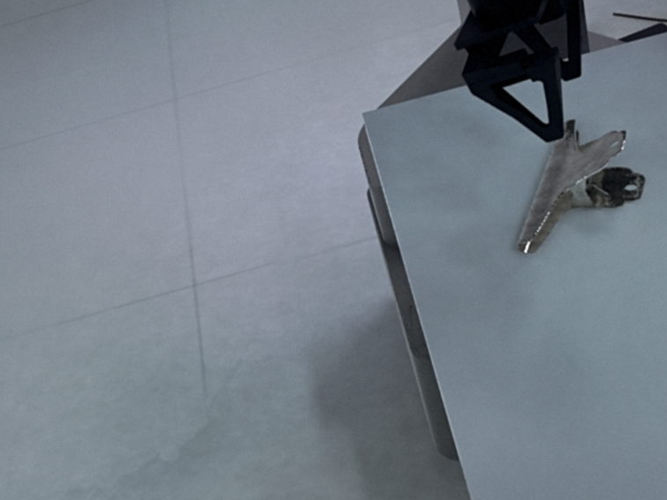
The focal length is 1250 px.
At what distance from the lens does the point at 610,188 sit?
1008 mm

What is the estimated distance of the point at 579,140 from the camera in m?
1.076

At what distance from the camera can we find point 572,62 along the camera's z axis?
98.8cm

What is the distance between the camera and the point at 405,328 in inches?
67.86

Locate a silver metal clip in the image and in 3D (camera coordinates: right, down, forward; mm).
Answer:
(569,168), at (191, -66, 1015)

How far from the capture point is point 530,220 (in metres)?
0.980

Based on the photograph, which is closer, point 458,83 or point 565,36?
point 565,36

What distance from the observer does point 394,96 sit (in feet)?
6.403

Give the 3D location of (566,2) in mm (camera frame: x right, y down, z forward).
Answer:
(172, -183, 926)

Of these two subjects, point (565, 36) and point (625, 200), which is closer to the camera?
point (625, 200)

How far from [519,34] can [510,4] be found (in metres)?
0.099

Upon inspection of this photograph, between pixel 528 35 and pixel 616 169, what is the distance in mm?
135

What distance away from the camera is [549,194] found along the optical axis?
99.8 centimetres

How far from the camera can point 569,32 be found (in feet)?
3.198

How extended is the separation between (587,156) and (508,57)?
15.4 centimetres

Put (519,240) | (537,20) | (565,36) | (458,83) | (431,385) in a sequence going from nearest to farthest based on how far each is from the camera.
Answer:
(537,20)
(519,240)
(565,36)
(431,385)
(458,83)

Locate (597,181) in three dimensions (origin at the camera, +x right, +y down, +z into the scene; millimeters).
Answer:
(215, -56, 1020)

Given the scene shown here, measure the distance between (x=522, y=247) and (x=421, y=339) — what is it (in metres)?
0.738
